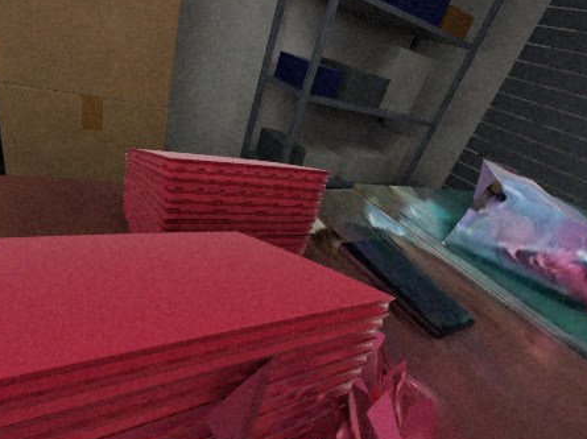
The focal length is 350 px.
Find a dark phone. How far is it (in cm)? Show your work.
Location: (416, 294)
Edge pixels: (347, 242), (459, 332)
Size in the image = √((459 − 347)² + (332 − 242)²) = 144 px
Physical size ≈ 15.7 cm
Depth = focal length × physical size / size in the image = 350 × 15.7 / 144 = 38.2 cm
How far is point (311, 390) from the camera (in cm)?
14.8
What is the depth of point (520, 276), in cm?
47.7
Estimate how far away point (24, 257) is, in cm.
15.2
